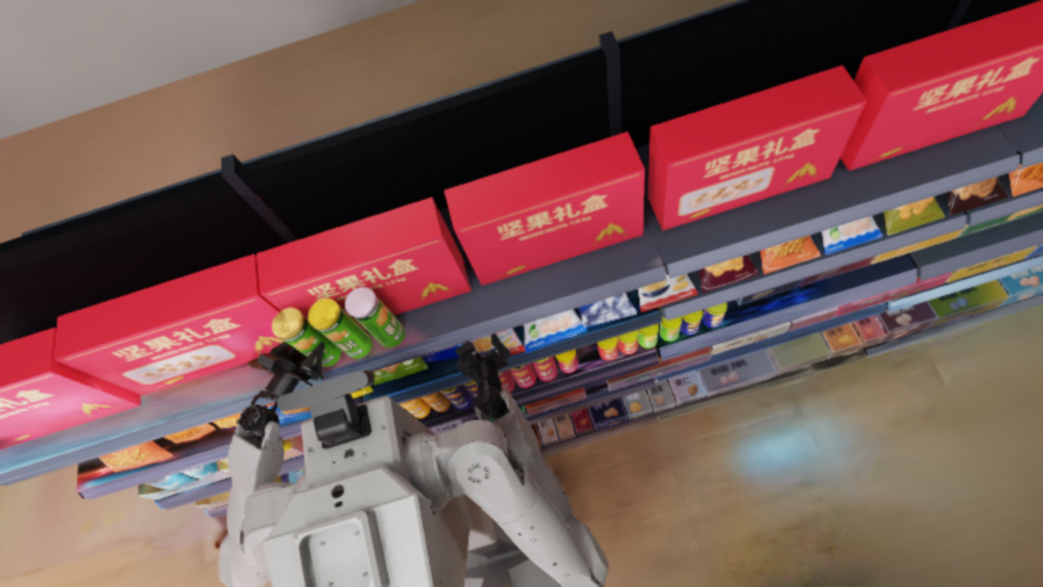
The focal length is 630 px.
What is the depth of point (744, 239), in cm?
154.7
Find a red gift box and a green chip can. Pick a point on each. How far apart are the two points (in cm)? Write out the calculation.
Red gift box: pixel (148, 336), depth ≈ 139.9 cm
Green chip can: pixel (355, 347), depth ≈ 152.0 cm
Difference across the image ≈ 42.9 cm
Depth difference = 152.0 - 139.9 = 12.1 cm
Distance = sqrt(difference across the image^2 + depth difference^2) = sqrt(42.9^2 + 12.1^2) = 44.6 cm
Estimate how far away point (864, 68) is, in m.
1.392
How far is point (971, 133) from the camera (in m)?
1.571
